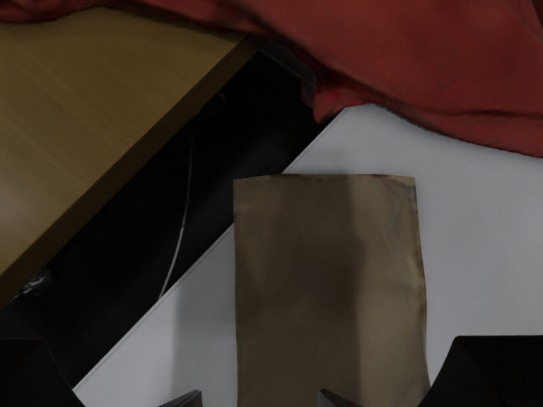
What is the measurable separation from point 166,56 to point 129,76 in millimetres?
29

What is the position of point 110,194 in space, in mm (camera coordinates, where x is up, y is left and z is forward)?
(6, 109, 262)

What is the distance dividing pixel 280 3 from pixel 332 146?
90mm

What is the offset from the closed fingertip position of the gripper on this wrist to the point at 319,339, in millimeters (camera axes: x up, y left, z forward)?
(0, -31, 65)

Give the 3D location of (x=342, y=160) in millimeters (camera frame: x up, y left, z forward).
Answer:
(28, -46, 247)

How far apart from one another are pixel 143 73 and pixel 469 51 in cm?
20.4

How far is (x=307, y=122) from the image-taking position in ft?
3.485

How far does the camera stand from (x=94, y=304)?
913mm

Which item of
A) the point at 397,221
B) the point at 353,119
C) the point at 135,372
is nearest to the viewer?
the point at 135,372

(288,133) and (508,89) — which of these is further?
(288,133)

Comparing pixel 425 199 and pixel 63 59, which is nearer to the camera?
pixel 425 199

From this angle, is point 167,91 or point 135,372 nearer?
point 135,372

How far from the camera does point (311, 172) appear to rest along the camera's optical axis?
24.4cm

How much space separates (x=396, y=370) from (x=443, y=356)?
0.028 metres

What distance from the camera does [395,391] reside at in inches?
8.14

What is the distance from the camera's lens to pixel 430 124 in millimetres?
243

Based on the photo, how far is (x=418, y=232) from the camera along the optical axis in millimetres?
231

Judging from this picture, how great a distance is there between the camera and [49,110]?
0.829ft

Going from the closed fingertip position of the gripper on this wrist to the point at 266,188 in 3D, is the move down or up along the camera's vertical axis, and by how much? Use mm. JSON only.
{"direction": "up", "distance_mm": 85}

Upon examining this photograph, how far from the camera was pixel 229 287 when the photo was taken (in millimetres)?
223

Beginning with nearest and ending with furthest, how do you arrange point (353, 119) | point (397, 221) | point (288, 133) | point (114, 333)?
point (397, 221), point (353, 119), point (114, 333), point (288, 133)

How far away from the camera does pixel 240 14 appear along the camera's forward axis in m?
0.228

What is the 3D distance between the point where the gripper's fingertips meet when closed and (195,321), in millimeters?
79

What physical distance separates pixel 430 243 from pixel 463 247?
0.020 meters

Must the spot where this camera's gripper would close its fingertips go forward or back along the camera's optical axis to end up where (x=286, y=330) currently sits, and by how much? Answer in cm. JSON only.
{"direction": "forward", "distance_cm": 6.6}

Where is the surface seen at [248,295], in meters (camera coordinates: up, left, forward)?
(-0.053, 0.013, 0.221)

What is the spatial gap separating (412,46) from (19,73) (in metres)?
0.254
